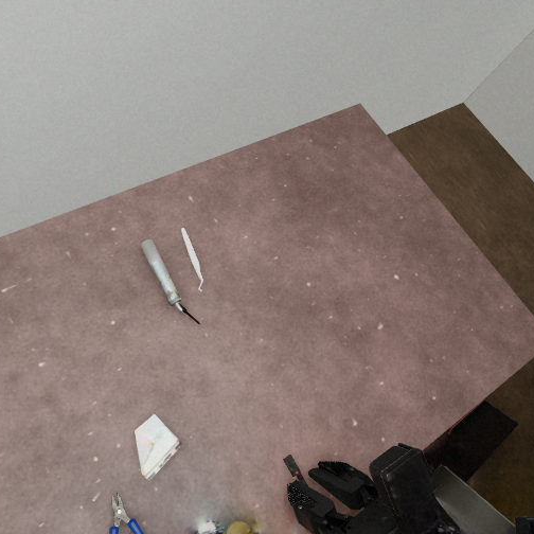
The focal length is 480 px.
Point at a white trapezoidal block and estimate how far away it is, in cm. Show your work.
Location: (149, 450)
Edges: (134, 430), (165, 462)
Span in the image = √((165 − 134)² + (462 − 430)²) = 45 px
Real span ≈ 5.8 cm
Distance from the camera = focal length × real span / span in the image = 480 × 5.8 / 45 = 61.9 cm
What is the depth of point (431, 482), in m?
0.45
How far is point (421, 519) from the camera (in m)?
0.44
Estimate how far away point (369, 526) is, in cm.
50.5
